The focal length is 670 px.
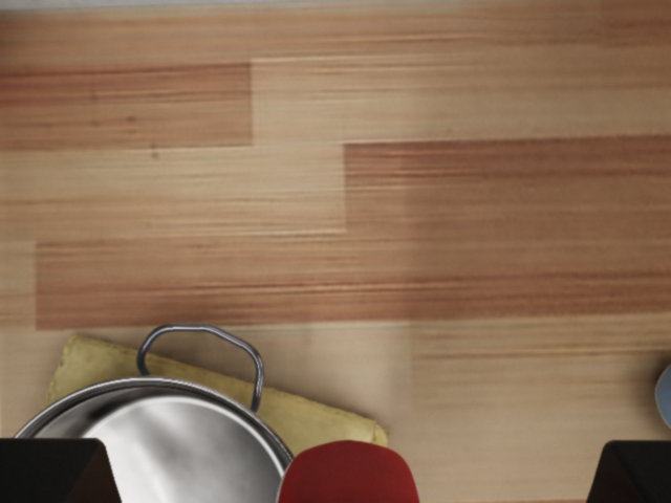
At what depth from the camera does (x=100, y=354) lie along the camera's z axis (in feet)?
0.724

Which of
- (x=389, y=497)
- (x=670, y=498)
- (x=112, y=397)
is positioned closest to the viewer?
(x=670, y=498)

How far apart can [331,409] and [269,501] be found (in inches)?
1.37

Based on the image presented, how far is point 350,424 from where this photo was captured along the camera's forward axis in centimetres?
21.7

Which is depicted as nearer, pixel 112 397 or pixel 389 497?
pixel 389 497

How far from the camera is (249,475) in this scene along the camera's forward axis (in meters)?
0.215

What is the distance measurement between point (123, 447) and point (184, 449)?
0.77 inches

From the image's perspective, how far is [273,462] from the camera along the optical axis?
0.215 m

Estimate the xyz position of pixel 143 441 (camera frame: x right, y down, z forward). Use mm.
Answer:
(-62, 61, 216)

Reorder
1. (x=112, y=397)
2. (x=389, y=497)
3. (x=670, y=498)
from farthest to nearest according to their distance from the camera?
(x=112, y=397), (x=389, y=497), (x=670, y=498)

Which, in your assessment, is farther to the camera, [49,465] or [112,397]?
[112,397]

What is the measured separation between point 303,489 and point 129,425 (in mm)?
101

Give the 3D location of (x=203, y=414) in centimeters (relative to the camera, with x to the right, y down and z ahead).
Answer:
(-4.3, 5.3, 21.7)

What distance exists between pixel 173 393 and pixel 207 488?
0.032 meters

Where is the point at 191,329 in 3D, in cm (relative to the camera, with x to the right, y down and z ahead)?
(-4.1, 2.2, 19.2)

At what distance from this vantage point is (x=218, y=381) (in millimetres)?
221

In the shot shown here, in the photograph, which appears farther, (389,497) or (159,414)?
(159,414)

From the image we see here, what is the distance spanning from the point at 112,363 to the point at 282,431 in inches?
2.36

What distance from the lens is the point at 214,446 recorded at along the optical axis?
0.216 metres

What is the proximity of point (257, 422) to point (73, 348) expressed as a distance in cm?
7.3

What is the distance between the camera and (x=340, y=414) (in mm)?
219

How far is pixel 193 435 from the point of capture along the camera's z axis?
0.710 ft

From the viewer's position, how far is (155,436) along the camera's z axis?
21.6 cm
